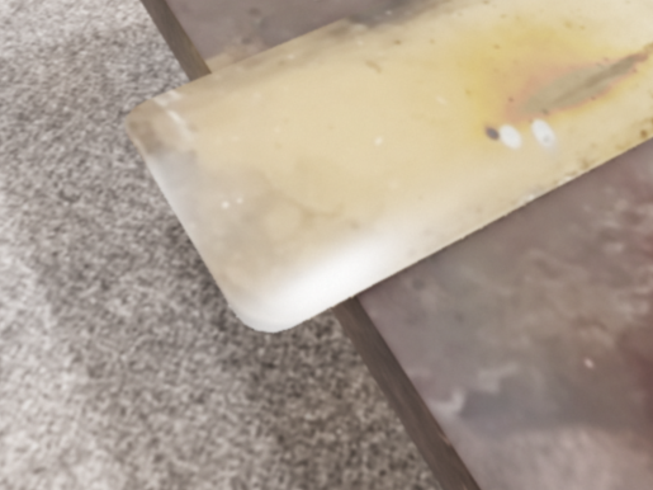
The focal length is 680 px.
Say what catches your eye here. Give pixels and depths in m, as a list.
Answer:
- yellowish fan blade (533, 23): 0.261 m

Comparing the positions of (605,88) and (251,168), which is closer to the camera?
(251,168)

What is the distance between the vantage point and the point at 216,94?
0.240m

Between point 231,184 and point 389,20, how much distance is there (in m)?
0.098

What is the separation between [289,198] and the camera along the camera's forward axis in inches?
8.53

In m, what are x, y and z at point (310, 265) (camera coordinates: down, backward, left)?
(0.006, -0.206, 0.005)

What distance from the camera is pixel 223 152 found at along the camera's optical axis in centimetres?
22.5

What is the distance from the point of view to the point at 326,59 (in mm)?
249

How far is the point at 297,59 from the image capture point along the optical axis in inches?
9.85

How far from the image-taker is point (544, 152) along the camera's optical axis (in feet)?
0.755

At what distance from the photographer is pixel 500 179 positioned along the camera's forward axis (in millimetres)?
224

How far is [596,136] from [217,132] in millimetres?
133

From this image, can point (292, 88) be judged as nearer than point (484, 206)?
No

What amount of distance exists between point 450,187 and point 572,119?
56 mm

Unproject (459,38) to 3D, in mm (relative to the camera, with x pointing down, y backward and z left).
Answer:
(-80, -255, -51)

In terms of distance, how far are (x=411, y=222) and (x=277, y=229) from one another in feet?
0.140

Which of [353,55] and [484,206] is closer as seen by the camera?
[484,206]

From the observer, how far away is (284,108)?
236mm
